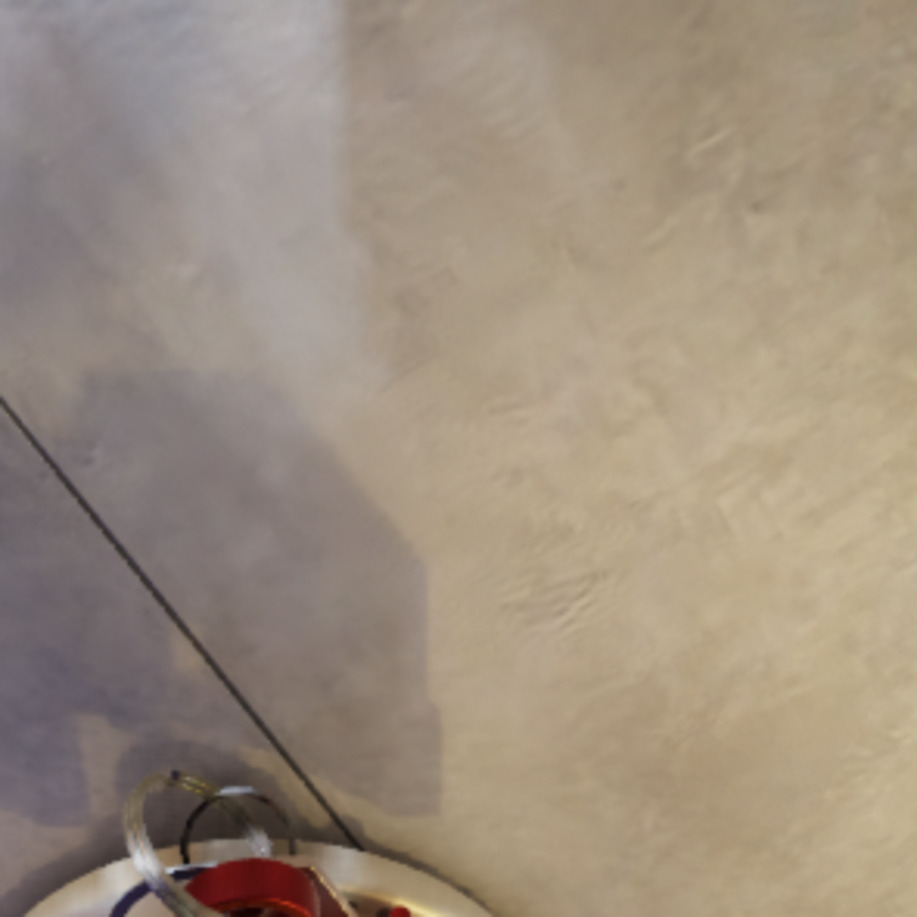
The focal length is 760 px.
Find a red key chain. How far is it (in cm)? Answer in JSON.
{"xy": [200, 915], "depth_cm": 9.1}
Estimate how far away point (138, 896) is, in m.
0.111
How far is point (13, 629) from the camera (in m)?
0.105
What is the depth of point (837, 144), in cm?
8.3
